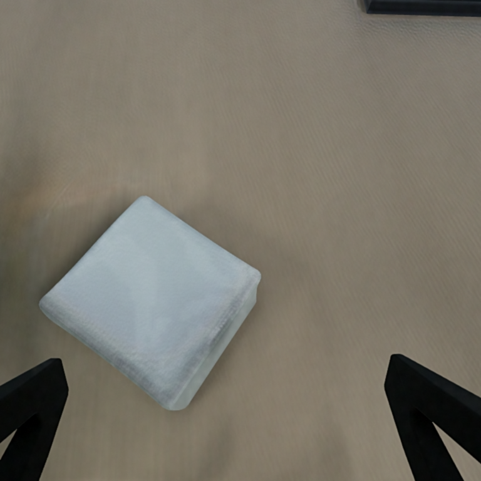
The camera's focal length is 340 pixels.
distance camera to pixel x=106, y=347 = 7.4 inches.
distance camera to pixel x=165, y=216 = 8.7 inches.
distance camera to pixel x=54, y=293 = 7.9 inches.
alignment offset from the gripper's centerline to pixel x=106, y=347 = 2.7 inches to the left, 1.9 inches down.
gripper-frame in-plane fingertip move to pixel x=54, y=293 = 4.0 inches to the left, 1.1 inches down.
